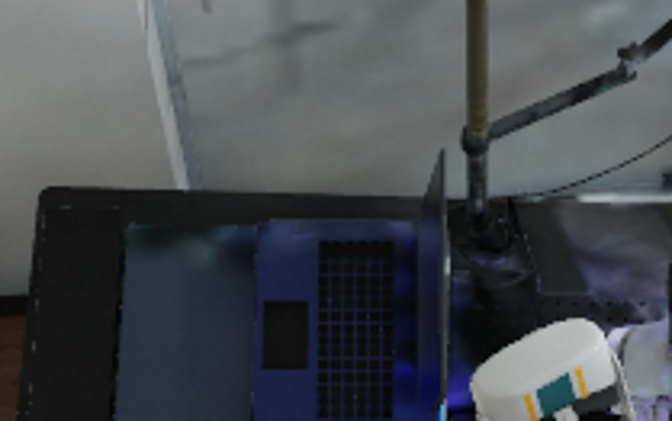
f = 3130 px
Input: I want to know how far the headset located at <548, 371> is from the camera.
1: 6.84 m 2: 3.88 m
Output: 2
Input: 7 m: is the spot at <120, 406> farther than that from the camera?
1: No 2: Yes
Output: 1
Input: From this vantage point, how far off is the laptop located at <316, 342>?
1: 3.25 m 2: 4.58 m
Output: 2
